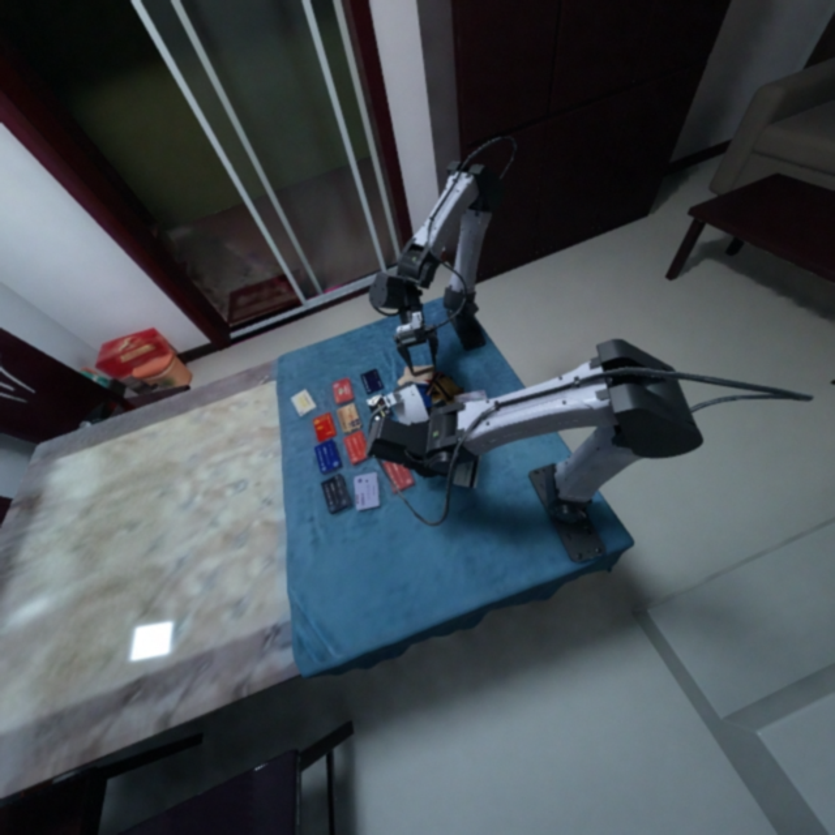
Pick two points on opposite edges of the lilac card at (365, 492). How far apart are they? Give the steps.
Actual span ~ 8.1 cm
Edges: (364, 474), (367, 507)
Apparent span = sqrt((367 - 364)**2 + (507 - 474)**2) = 33 px
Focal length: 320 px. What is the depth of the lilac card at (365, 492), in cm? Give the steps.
Depth = focal length * actual span / apparent span = 320 * 8.1 / 33 = 78.5 cm
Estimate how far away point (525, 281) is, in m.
2.31
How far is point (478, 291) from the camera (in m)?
2.34
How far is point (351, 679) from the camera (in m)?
1.22
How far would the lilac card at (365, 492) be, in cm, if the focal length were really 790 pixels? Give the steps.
Depth = focal length * actual span / apparent span = 790 * 8.1 / 33 = 193.9 cm
